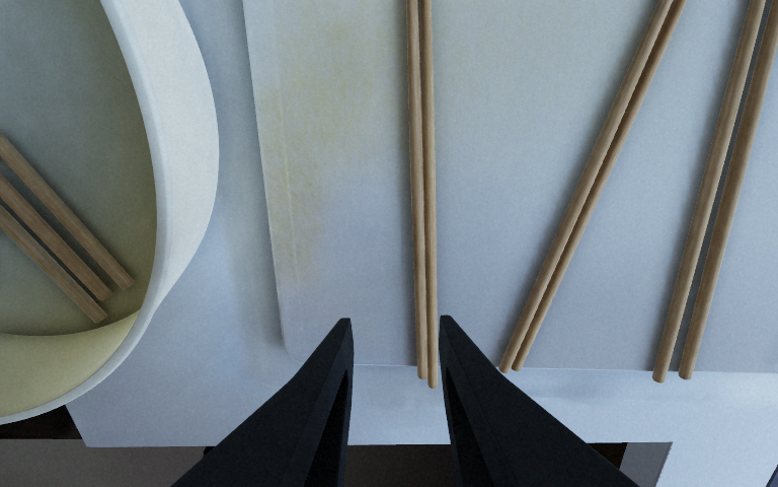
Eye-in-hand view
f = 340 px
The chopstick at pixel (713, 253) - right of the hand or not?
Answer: Yes
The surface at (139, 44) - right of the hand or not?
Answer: No
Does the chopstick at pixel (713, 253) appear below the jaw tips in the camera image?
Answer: No
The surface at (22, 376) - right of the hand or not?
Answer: No
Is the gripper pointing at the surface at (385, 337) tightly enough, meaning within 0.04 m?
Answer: No
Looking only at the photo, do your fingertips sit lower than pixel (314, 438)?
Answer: No
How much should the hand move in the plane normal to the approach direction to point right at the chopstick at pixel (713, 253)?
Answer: Right 18.3 cm; down 2.7 cm
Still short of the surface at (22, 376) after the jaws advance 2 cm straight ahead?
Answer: Yes
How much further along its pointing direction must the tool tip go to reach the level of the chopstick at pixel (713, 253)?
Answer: 8.6 cm
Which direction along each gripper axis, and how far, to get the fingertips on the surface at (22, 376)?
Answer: Left 20.0 cm; down 7.9 cm; forward 4.3 cm
